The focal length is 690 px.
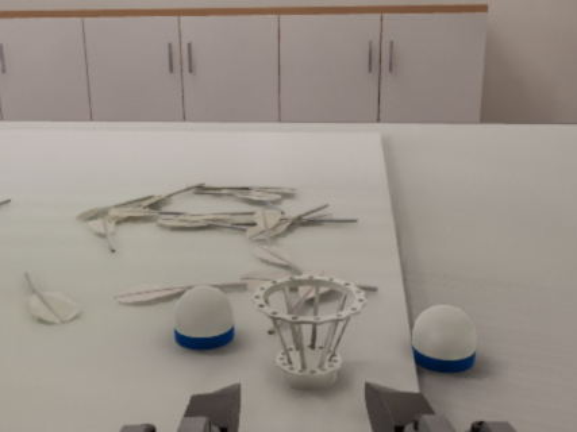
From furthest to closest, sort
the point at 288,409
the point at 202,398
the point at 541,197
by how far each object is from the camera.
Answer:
the point at 541,197 > the point at 288,409 > the point at 202,398

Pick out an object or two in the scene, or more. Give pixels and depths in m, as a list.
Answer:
- white feather (149,294): 0.348 m

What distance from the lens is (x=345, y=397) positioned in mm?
259

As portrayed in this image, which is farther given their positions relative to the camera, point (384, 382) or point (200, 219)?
point (200, 219)

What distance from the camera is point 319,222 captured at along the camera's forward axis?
46.9 centimetres

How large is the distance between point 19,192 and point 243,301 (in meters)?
0.287

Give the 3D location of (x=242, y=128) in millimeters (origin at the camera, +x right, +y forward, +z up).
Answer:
(-56, 840, 106)

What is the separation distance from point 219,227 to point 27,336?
17.3 centimetres

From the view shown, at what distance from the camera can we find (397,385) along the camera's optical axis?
0.266m

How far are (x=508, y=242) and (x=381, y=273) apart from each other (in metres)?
0.108

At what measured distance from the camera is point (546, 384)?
0.278 m

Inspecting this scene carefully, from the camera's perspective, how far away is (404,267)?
0.398 meters

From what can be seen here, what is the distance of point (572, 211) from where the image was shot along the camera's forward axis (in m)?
0.503

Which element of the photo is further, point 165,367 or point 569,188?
point 569,188

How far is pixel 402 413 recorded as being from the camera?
0.180 m

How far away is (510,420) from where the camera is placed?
0.254 m

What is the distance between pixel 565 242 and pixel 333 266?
0.157 m

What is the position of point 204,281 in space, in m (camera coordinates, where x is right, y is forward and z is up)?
(-0.045, 0.370, -0.035)
